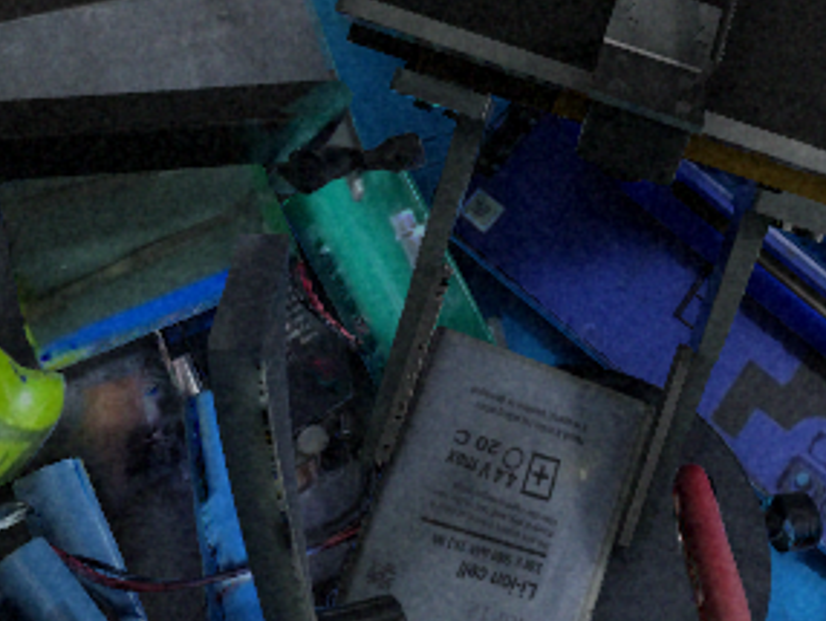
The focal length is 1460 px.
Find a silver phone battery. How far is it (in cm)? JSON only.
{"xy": [512, 454], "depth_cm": 39.0}
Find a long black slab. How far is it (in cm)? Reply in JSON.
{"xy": [281, 116], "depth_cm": 31.4}
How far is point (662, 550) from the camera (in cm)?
39.4
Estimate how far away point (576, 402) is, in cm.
39.5
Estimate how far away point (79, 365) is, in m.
0.412
